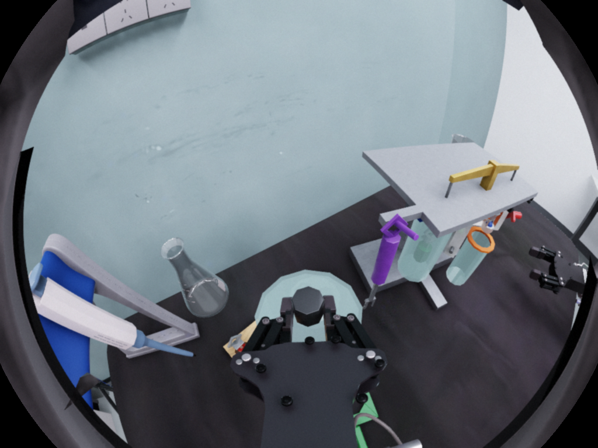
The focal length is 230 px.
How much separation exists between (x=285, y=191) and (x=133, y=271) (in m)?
0.542

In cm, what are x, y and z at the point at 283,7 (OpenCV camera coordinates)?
(-3.6, -51.0, 36.1)

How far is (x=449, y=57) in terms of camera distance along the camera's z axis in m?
0.744

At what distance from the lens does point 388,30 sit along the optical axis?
52.2cm

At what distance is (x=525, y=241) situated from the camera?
0.390 metres

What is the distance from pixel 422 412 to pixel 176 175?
0.668 metres

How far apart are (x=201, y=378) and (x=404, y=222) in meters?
0.349

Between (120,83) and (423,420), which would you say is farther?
(120,83)

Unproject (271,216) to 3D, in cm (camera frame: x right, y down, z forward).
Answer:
(-9.1, -2.6, 74.2)

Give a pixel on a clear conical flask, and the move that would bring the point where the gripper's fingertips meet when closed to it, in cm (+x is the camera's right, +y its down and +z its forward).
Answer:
(212,289), offset (-14.6, 4.1, 15.1)

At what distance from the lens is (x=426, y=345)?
283mm

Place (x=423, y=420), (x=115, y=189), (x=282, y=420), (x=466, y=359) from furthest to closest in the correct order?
(x=115, y=189) > (x=466, y=359) > (x=423, y=420) > (x=282, y=420)

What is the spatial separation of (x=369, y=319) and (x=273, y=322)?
0.239 meters

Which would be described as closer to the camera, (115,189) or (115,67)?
(115,67)

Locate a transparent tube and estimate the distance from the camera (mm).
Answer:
(465, 265), 315 mm

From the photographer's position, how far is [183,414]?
223 mm

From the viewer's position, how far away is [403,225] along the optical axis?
0.539ft

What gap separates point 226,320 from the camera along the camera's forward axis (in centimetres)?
34.5

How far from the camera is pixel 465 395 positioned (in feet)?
0.679
